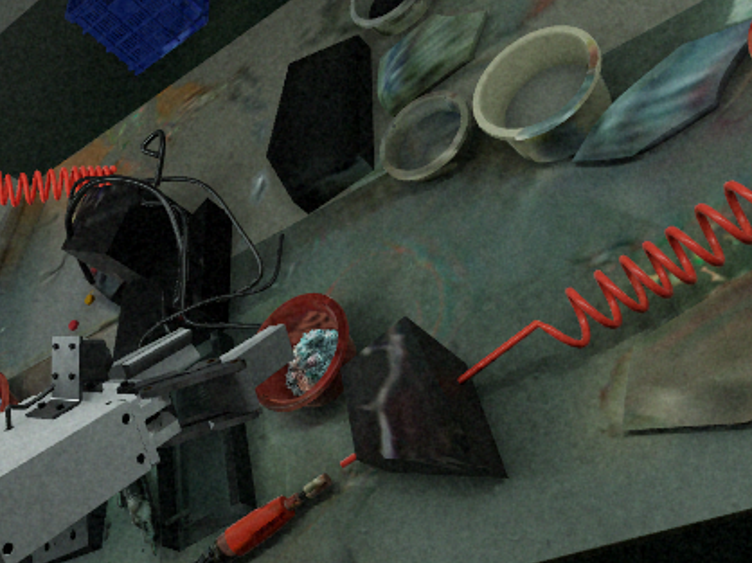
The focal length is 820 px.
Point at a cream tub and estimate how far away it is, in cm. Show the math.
Position in the image: (553, 103)
Opposite edges: (509, 141), (587, 32)
Size in the image = √((587 − 509)² + (141 − 32)²) = 134 px
True size ≈ 16.4 cm
Depth = focal length × true size ÷ size in the image = 820 × 16.4 ÷ 134 = 100.4 cm
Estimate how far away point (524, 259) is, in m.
1.02
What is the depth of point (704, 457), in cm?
78.7
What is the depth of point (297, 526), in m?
1.05
